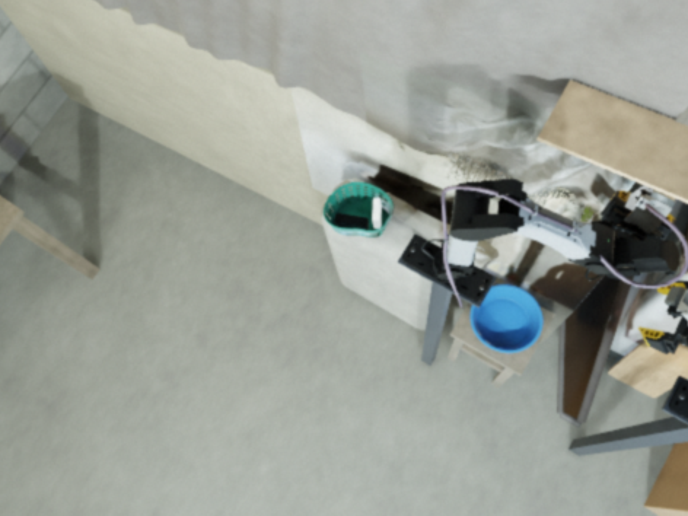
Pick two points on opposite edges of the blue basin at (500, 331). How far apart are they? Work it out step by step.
Physical size: about 22.0 cm
Edge pixels: (483, 343), (531, 295)
Size in the image = sqrt((531 - 483)^2 + (343 - 295)^2) = 68 px
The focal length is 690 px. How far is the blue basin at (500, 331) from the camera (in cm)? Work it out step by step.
Depth = focal length * physical size / size in the image = 690 * 22.0 / 68 = 223.2 cm
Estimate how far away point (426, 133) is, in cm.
170.8
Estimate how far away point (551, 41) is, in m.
1.225
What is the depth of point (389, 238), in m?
2.116
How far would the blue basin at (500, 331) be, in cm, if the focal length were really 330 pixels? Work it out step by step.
Depth = focal length * physical size / size in the image = 330 * 22.0 / 68 = 106.8 cm
